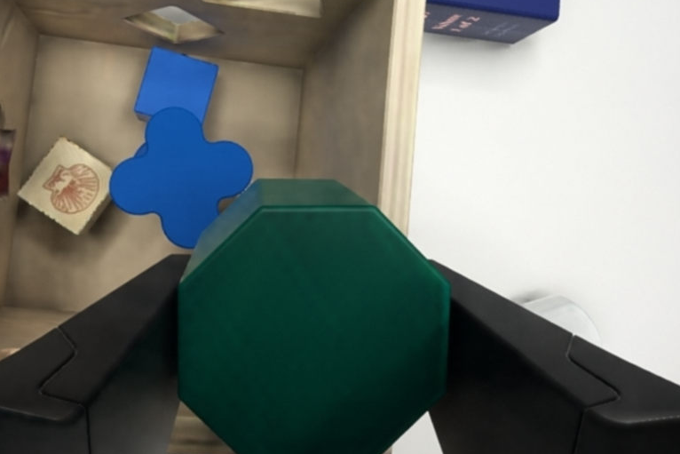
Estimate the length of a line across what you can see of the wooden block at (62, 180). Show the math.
Actual size ≈ 3.5 cm
Edge pixels: (38, 164), (104, 209)
Apparent size = sqrt((104 - 38)^2 + (209 - 164)^2) = 80 px
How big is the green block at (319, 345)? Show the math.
Actual size ≈ 4.4 cm
Edge pixels: (205, 228), (404, 433)
Apparent size = sqrt((404 - 205)^2 + (433 - 228)^2) = 286 px
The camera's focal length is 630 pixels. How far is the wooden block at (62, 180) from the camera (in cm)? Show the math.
Depth = focal length * actual size / apparent size = 630 * 3.5 / 80 = 27.6 cm
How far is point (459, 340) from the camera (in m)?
0.087
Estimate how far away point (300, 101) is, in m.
0.301
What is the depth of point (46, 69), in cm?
28.3
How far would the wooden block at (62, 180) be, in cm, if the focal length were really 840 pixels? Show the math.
Depth = focal length * actual size / apparent size = 840 * 3.5 / 80 = 36.8 cm
